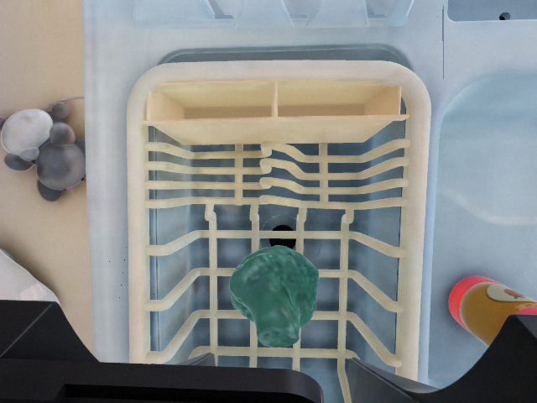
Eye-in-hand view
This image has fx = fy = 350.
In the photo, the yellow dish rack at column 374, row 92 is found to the right of the gripper.
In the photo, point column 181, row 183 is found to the left of the gripper.
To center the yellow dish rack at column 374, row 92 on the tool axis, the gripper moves 4.3 cm right and 10.5 cm up.
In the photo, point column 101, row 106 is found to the left of the gripper.
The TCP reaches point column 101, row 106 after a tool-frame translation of 8.5 cm left, 10.1 cm up and 5.2 cm forward.
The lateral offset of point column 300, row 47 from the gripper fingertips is 0.6 cm right.
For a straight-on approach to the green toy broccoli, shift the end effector 0.0 cm right and 1.9 cm up.
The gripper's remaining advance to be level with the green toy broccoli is 2.3 cm.
